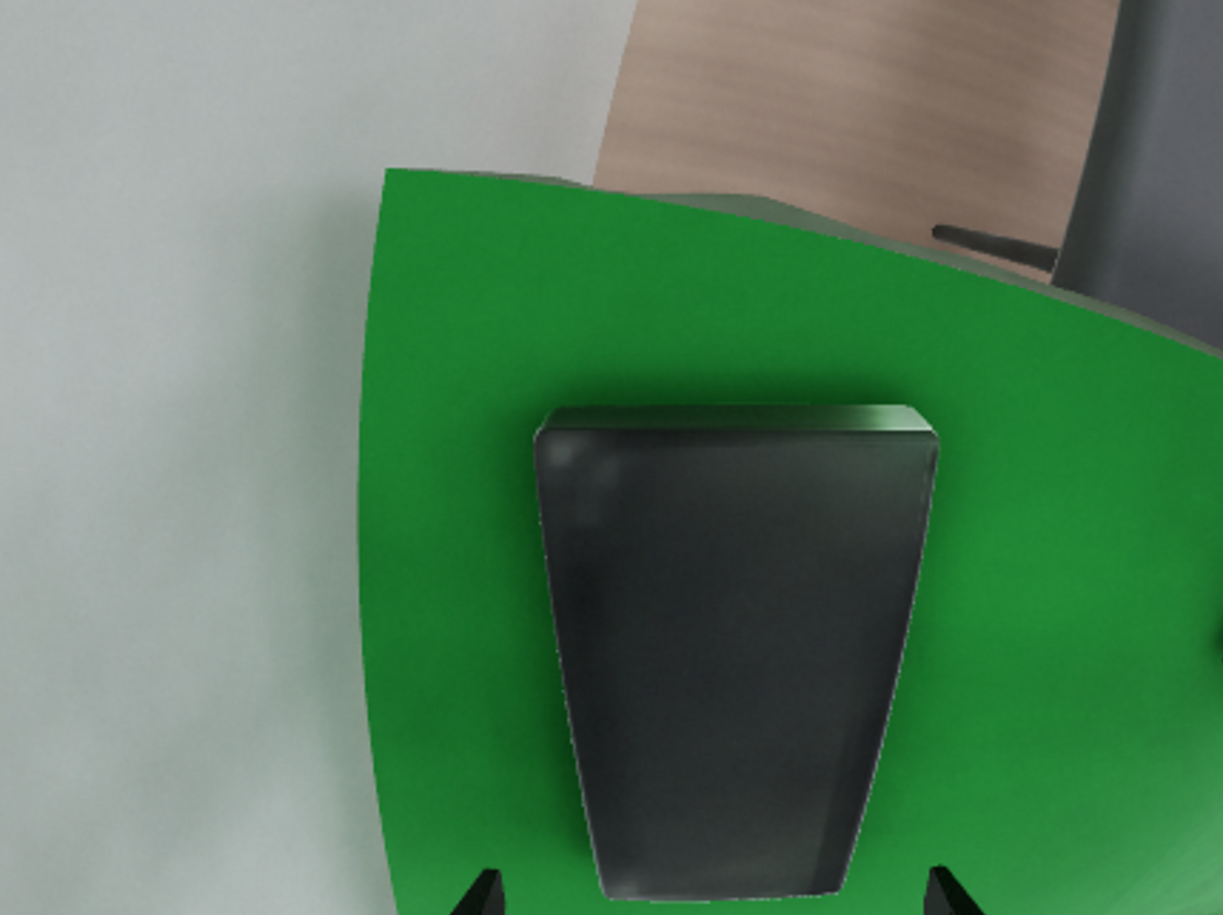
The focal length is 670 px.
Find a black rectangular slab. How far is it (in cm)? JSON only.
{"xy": [697, 574], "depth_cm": 13.4}
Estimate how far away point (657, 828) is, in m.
0.167
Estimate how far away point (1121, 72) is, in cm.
32.8
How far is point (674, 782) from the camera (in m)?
0.159
